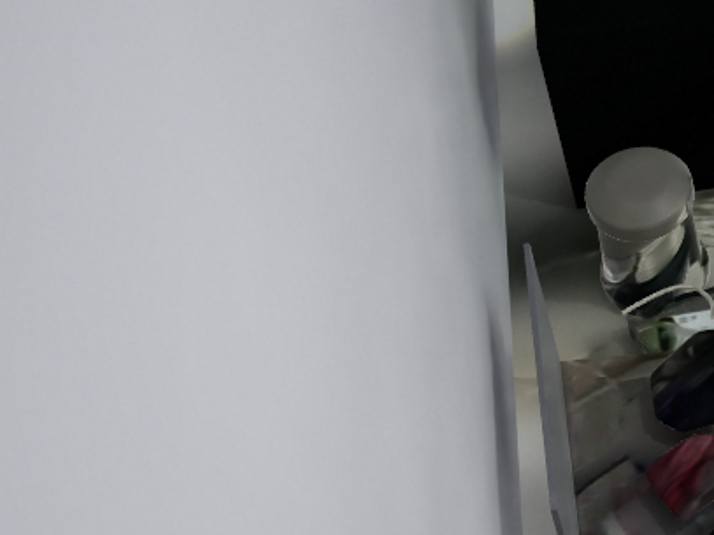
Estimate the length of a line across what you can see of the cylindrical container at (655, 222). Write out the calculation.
True size ≈ 12.4 cm
Opposite edges: (598, 235), (692, 215)
Apparent size = √((692 − 598)² + (235 − 215)²) = 96 px
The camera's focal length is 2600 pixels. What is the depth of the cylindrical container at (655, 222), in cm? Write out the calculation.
Depth = focal length × true size ÷ apparent size = 2600 × 12.4 ÷ 96 = 335.8 cm
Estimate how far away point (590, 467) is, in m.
3.264
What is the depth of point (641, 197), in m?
3.304
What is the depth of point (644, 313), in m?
3.398
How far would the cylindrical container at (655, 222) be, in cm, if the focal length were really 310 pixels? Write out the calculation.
Depth = focal length × true size ÷ apparent size = 310 × 12.4 ÷ 96 = 40.0 cm
